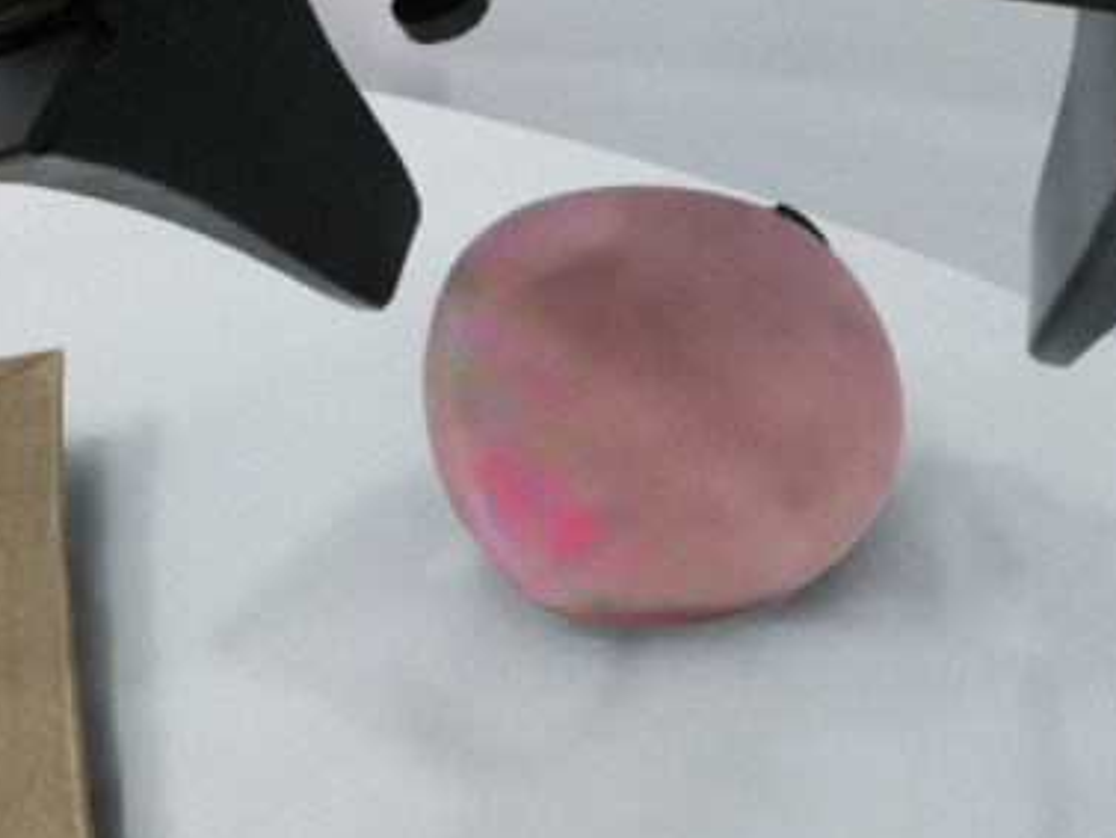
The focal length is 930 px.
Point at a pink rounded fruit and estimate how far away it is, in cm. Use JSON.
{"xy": [706, 380], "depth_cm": 10.3}
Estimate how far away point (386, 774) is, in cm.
11.2
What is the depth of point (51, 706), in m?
0.110
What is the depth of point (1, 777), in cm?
10.1
